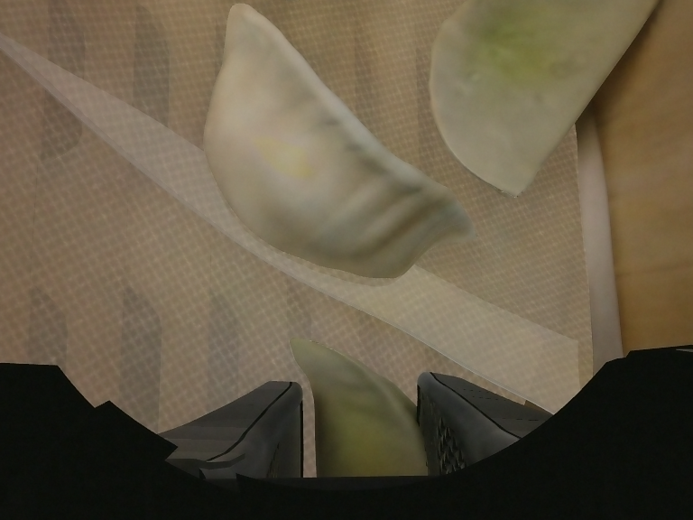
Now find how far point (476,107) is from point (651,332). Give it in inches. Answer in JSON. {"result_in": 2.0}
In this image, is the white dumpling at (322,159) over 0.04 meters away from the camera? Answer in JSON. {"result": true}
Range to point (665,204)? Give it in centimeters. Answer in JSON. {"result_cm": 11.7}
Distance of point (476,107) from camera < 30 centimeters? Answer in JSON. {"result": true}
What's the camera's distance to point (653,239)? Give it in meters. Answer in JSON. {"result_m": 0.118}
